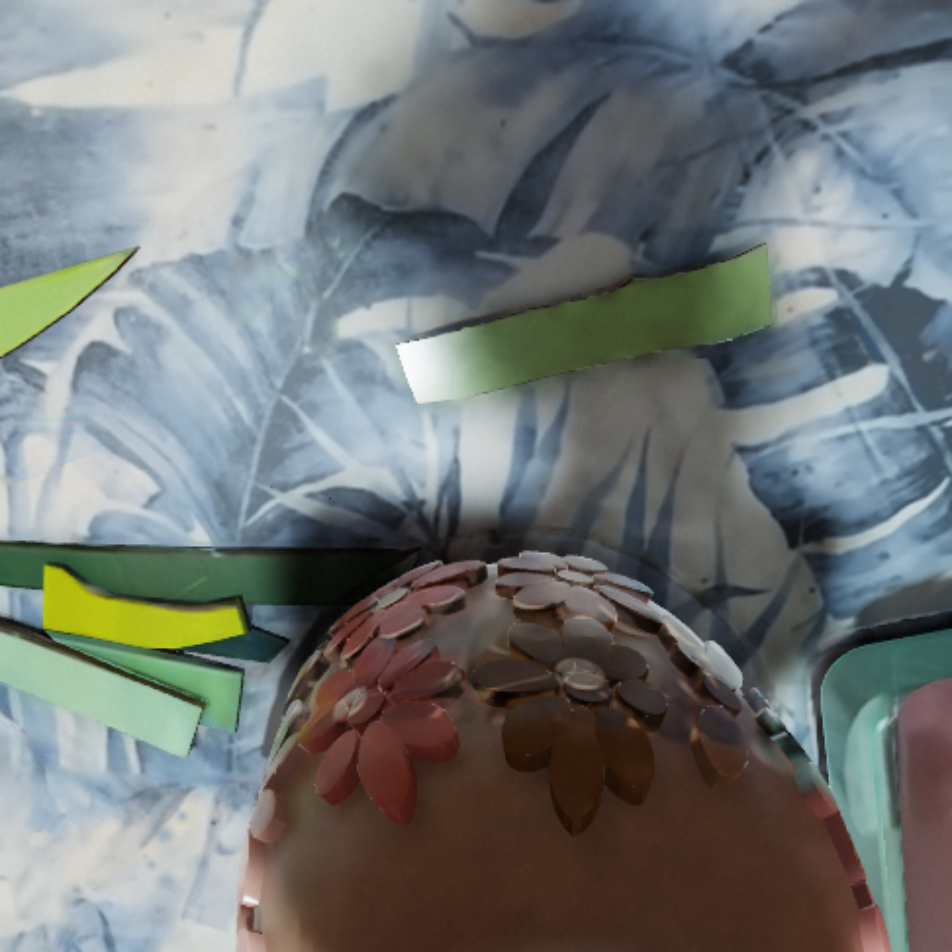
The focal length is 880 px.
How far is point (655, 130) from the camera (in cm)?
26.7
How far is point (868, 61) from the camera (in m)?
0.26
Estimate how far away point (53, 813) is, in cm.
35.3
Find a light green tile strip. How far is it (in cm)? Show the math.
Pixel: (694, 294)
Edge pixels: (407, 382), (769, 285)
Apparent size = sqrt((769 - 407)**2 + (382 - 285)**2) = 375 px
Actual size ~ 11.6 cm
Distance = focal length * actual size / apparent size = 880 * 11.6 / 375 = 27.2 cm
